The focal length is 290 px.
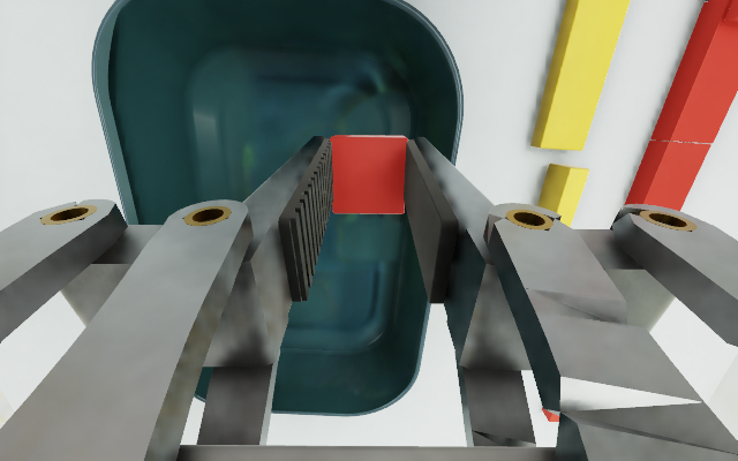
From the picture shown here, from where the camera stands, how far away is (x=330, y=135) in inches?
7.26

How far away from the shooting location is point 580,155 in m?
0.192

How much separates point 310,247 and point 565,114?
7.20 inches

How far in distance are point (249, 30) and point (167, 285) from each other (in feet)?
0.540

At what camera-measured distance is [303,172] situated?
0.072 meters

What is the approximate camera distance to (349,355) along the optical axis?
0.780ft

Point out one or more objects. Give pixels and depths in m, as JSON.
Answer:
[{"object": "long yellow block", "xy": [587, 50], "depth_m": 0.159}, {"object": "small red block", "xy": [366, 187], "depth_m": 0.106}]

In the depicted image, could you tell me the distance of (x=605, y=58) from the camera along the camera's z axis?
0.526 feet

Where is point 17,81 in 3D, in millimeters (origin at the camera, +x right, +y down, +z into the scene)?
(-215, -91, 176)

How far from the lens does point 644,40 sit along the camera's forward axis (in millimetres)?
169

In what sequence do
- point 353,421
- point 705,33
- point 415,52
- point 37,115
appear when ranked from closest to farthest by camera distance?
point 415,52 < point 705,33 < point 37,115 < point 353,421

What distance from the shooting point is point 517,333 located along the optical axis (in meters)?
0.044

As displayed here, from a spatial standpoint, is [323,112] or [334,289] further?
[334,289]

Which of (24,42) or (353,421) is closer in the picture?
(24,42)

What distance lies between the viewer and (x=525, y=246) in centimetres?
3.4

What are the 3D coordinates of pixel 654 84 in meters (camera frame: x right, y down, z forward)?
(0.176, -0.090, 0.177)

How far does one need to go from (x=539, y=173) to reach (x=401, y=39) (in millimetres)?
128

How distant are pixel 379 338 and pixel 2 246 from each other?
226 mm
